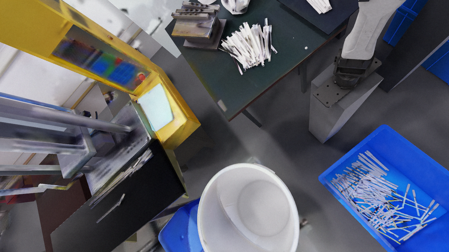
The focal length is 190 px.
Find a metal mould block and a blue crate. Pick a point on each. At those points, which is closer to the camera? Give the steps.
Metal mould block: at (205, 30), depth ≈ 81.6 cm
Blue crate: at (434, 182), depth ≈ 101.4 cm
Comparison: 81.6 < 101.4
Closer to the camera: metal mould block
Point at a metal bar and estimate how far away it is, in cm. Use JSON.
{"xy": [205, 16], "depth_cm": 80.3}
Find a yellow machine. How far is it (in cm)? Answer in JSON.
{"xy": [59, 45], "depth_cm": 75.2}
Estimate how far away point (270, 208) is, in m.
1.50
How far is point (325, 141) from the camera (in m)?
1.44
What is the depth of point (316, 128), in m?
1.21
